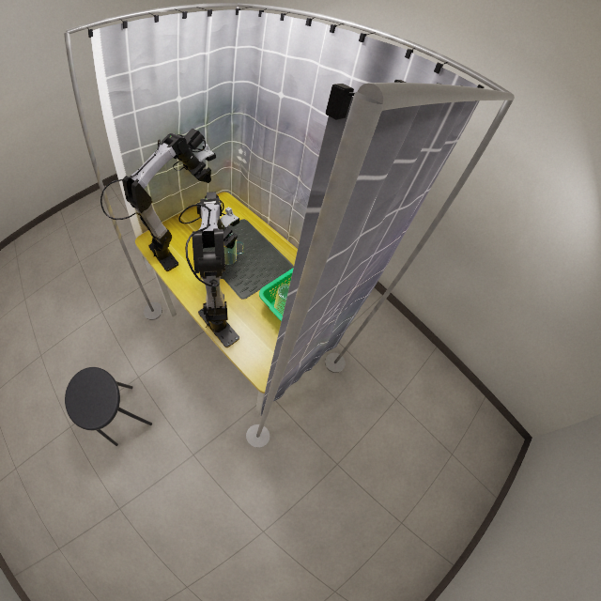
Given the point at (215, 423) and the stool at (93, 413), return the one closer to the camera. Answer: the stool at (93, 413)
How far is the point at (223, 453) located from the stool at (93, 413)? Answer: 2.5 feet
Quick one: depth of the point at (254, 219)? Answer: 4.9 feet
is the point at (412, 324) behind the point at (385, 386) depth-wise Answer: yes
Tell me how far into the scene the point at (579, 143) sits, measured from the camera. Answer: 2.5 feet
